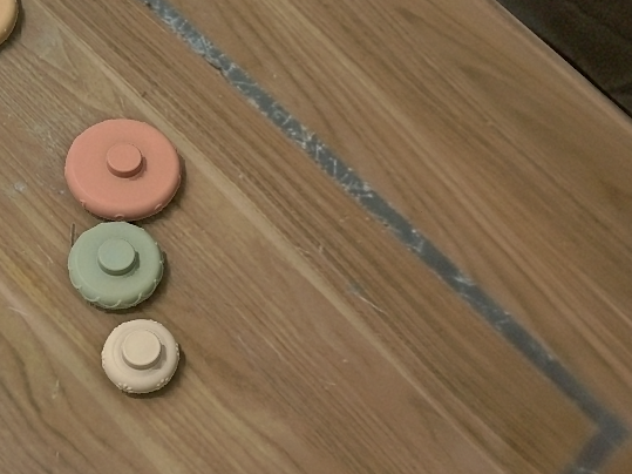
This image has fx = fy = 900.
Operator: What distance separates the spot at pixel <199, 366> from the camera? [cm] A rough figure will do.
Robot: 64
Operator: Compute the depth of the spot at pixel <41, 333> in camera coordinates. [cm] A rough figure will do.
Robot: 63
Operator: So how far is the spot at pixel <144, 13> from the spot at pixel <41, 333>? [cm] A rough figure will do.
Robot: 30
